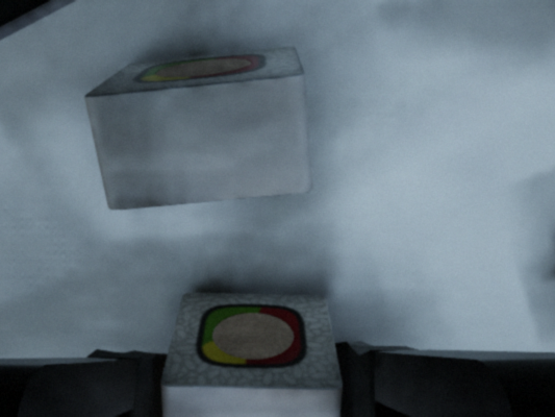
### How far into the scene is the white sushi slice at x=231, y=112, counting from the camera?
9.6 cm

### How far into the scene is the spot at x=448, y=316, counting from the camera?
15.5 cm

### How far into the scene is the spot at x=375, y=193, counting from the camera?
14.2 cm

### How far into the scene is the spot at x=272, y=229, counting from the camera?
14.5 cm

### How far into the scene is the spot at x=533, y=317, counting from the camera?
15.6 cm

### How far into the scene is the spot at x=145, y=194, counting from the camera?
10.2 cm

